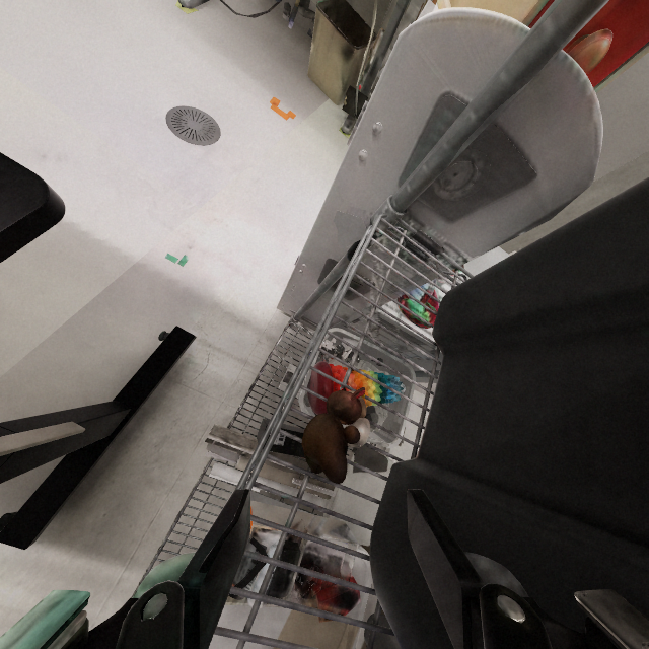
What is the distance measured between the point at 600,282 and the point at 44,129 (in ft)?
5.185

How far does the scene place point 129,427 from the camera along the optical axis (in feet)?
2.238

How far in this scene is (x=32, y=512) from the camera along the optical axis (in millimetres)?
512

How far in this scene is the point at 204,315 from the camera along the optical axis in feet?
2.750

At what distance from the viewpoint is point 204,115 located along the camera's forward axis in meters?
1.050

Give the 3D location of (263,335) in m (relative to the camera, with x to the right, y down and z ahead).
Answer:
(-0.267, 0.046, 0.903)

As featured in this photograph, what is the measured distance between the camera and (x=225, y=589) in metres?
0.068

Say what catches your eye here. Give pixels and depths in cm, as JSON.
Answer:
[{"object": "brown plush toy", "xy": [345, 405], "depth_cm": 16.4}]

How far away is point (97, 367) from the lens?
27.11 inches

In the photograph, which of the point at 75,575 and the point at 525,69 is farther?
the point at 75,575

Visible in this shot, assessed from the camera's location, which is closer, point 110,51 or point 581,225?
point 581,225

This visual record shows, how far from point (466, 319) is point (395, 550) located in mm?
202

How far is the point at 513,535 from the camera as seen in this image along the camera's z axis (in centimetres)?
10.3

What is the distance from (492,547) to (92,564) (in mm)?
1052

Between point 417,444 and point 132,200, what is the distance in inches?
49.20

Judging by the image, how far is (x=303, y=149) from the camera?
123.6 cm

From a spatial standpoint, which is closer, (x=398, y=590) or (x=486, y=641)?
(x=486, y=641)

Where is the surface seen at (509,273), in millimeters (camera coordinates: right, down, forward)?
(175, -48, 196)
